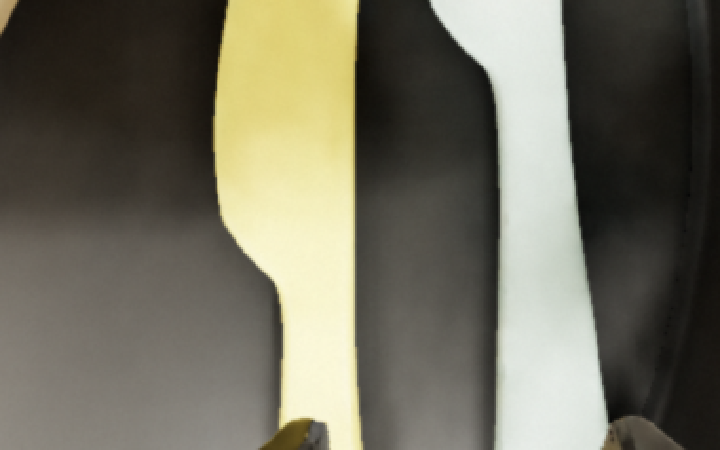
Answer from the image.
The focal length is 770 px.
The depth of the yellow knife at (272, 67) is 121 millimeters.
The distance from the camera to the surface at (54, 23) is 125 millimeters.
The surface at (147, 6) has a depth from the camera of 125 millimeters.
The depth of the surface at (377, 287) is 135 millimeters.
